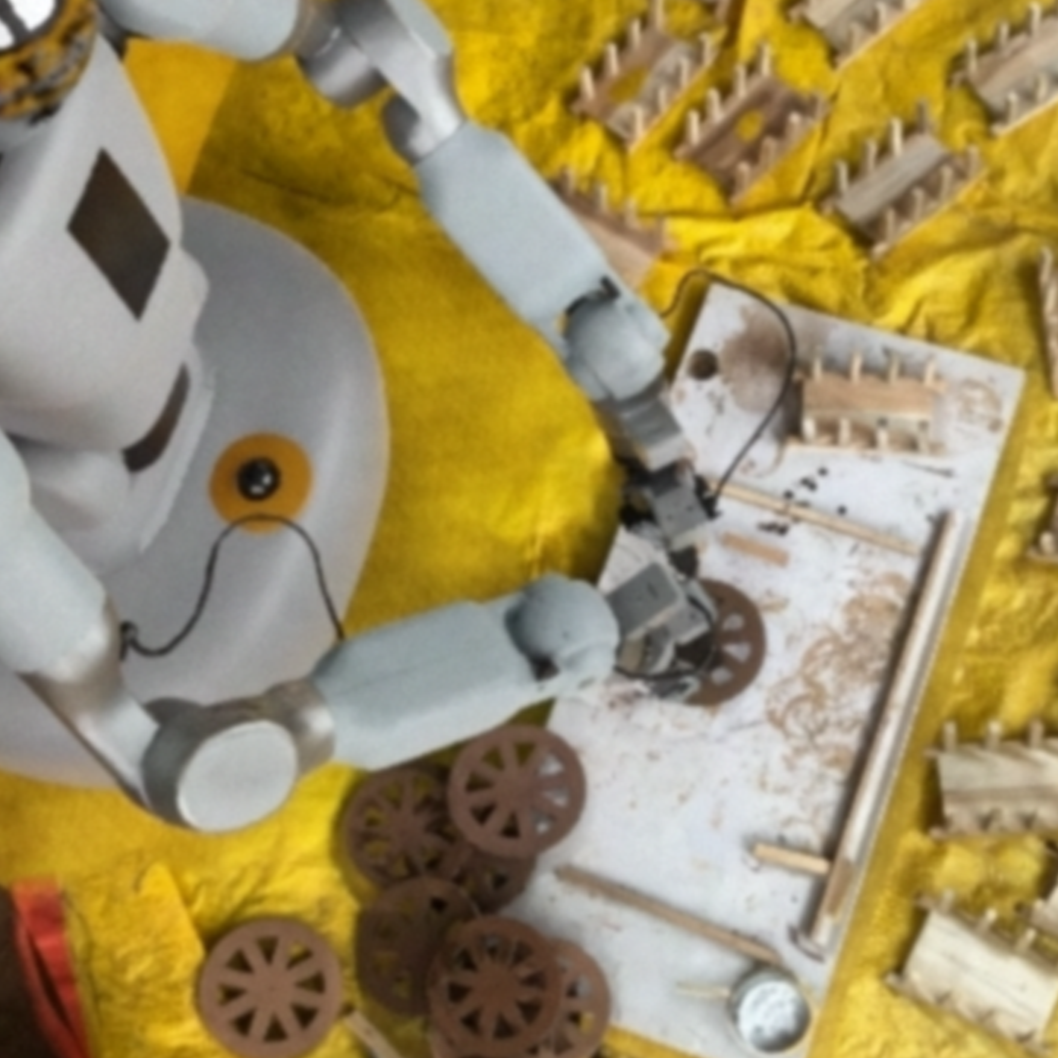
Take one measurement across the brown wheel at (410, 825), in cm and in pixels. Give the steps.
Actual size ≈ 10.6 cm
Endpoints: (346, 845), (450, 813)
Size in the image = √((450 - 346)² + (845 - 813)²) = 109 px
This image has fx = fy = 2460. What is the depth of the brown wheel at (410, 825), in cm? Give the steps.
Depth = focal length · actual size / size in the image = 2460 · 10.6 / 109 = 239.2 cm
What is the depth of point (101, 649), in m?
1.78
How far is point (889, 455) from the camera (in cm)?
248.2
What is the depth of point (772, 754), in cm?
236.0
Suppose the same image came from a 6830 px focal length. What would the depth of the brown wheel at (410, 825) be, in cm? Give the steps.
Depth = focal length · actual size / size in the image = 6830 · 10.6 / 109 = 664.2 cm
